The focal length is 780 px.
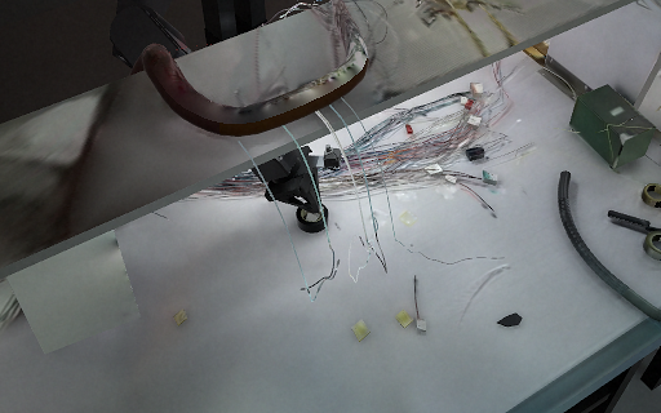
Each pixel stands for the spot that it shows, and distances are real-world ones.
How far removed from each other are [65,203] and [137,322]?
365 millimetres

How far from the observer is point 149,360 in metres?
1.21

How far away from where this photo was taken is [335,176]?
1.46 m

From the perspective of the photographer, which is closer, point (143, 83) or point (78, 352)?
point (143, 83)

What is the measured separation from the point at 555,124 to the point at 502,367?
0.57 meters

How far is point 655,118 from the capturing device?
1.56 meters

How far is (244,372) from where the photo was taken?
3.914ft

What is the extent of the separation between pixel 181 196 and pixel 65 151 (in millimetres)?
169

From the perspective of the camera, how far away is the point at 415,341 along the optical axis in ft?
4.03

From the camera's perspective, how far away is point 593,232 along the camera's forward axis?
1.37 meters

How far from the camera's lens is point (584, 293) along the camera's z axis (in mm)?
1285

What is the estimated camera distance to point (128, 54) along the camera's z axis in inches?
51.44

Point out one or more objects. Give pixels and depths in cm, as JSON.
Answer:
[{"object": "small olive ring", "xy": [648, 198], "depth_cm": 139.6}, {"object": "dark green box", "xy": [620, 142], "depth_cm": 140.9}, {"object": "dark grey tube", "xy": [602, 274], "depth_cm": 129.0}]

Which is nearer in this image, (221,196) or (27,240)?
(27,240)

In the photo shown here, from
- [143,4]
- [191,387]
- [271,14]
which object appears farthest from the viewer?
[271,14]

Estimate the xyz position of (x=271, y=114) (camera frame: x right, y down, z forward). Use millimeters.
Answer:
(-75, -118, 995)

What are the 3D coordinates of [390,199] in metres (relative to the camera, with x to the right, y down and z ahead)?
(0.109, -0.013, 1.419)

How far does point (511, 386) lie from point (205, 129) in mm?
595
